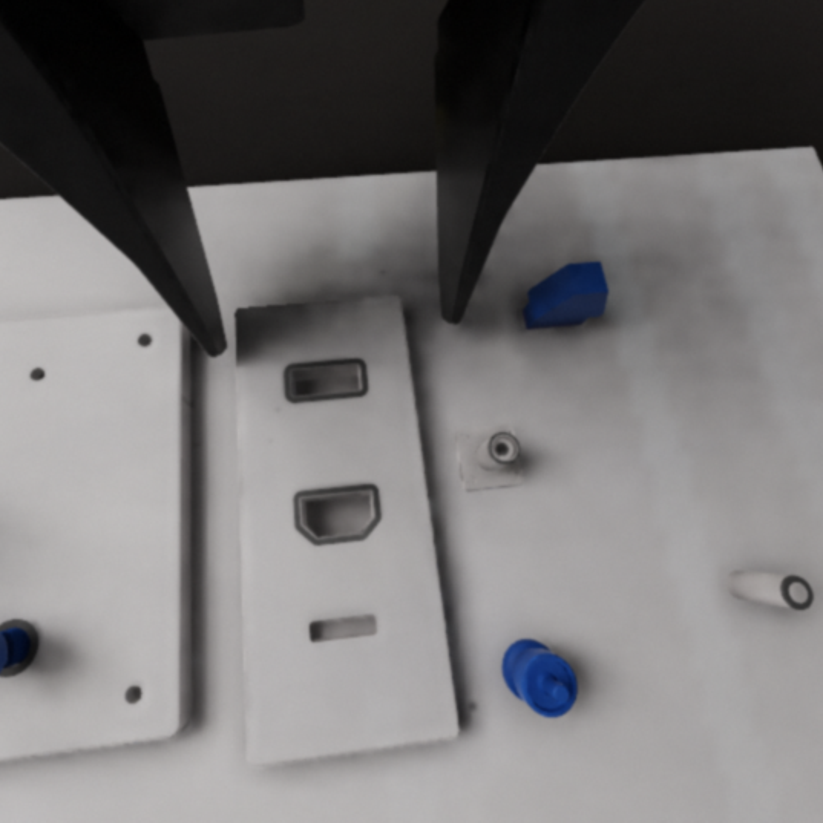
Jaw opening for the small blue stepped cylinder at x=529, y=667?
About 1.3 cm.
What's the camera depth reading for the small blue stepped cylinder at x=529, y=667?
About 11.6 cm.
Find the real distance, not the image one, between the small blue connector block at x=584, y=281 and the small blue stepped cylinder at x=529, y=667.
About 9.8 cm.
